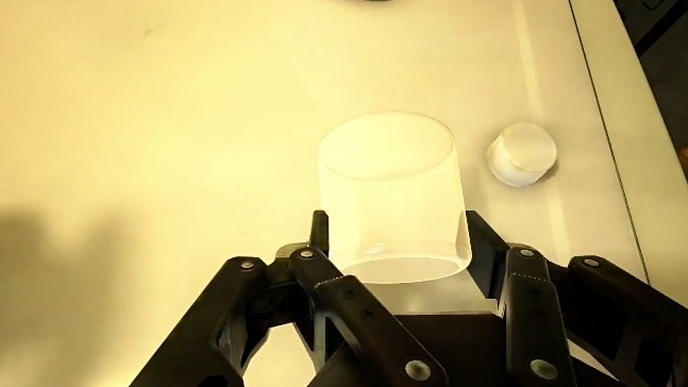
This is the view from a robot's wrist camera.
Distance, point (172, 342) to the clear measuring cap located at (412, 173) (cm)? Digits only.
9.6

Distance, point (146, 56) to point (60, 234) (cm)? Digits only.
13.3

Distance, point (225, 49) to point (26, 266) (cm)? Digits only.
17.9

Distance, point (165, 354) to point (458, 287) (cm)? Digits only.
15.7

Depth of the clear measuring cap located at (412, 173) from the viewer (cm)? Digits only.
14.2

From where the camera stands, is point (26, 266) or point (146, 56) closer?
point (26, 266)

